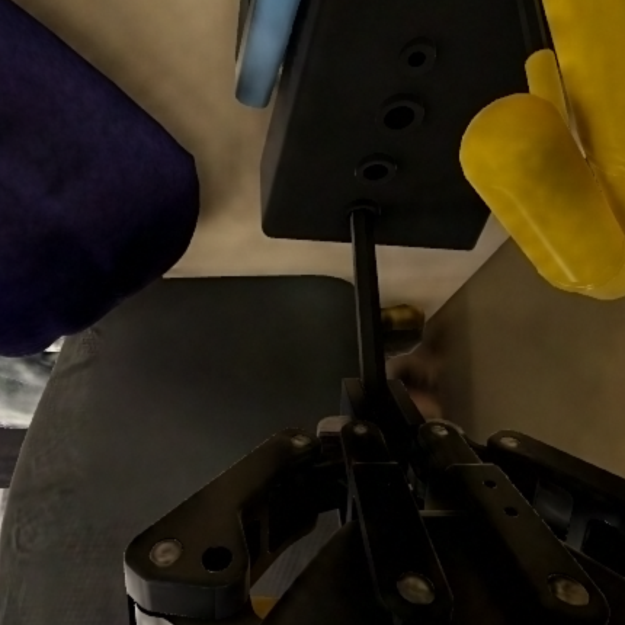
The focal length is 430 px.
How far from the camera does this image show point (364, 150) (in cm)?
16.2

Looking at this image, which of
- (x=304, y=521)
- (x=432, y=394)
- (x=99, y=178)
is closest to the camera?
(x=304, y=521)

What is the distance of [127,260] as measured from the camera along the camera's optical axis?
0.628 feet

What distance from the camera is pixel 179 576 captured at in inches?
2.97

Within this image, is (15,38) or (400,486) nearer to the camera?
(400,486)

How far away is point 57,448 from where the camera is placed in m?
0.307

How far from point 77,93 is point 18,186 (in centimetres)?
3.9

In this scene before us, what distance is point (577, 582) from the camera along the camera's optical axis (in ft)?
0.242

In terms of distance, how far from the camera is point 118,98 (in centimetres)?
16.3

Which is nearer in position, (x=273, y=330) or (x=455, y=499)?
(x=455, y=499)

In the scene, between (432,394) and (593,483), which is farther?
(432,394)

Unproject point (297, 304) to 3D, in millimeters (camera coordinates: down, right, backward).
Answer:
(-6, -13, -349)

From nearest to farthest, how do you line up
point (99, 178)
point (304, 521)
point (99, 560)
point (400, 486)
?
point (400, 486), point (304, 521), point (99, 178), point (99, 560)

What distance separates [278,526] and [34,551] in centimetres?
27.0

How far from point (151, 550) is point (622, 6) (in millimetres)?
100

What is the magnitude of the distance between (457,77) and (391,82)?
0.82 inches

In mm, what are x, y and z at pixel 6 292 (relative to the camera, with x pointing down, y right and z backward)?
(-7, -110, -153)

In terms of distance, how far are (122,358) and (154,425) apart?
0.059 metres

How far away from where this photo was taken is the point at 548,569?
76 millimetres

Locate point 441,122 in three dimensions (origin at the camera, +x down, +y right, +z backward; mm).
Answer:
(-66, 45, -154)

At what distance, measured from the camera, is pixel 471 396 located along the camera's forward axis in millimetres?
361

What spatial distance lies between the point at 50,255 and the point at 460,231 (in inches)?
6.90

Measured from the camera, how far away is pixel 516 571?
7.7cm
